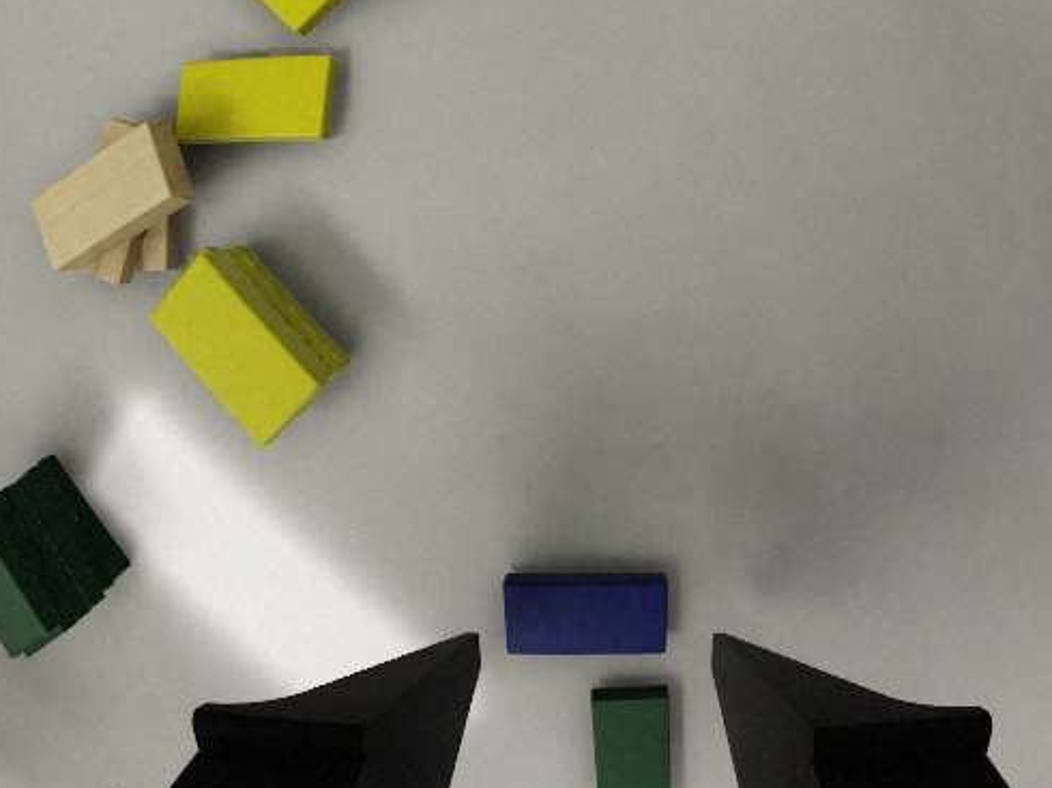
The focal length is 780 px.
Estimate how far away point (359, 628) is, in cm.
20.8
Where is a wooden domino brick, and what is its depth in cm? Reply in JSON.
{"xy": [110, 202], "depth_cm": 14.9}
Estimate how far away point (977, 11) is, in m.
0.16
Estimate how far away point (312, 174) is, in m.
0.18
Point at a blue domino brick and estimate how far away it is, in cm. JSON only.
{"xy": [604, 617], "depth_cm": 19.8}
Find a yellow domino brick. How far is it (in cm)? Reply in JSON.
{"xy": [196, 314], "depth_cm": 15.6}
